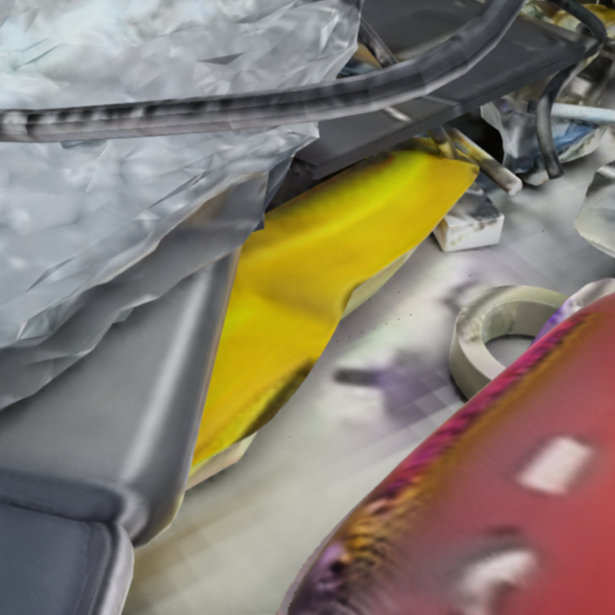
(1) Can you measure the dark grey cable at (458,54) to the surface at (232,581)?
Solution: 143 mm.
(2) What's the 3D distance the surface at (234,607) to the surface at (16,300)?
Solution: 82 mm.
(3) Please tell me the depth of the surface at (134,575) as seen from the camera.
Solution: 199 mm.
(4) Next: the dark grey cable at (458,54) or the surface at (179,293), which is closer to the camera?
Solution: The dark grey cable at (458,54).
(5) Need depth of the surface at (16,300) from the camera.
Solution: 141 mm.
(6) What's the camera's distance to the surface at (234,607)?
Solution: 195 mm.
(7) At what distance from the camera does the surface at (596,525) appear?
Solution: 144 mm.
(8) Let me know the depth of the surface at (232,581).
Solution: 200 mm.
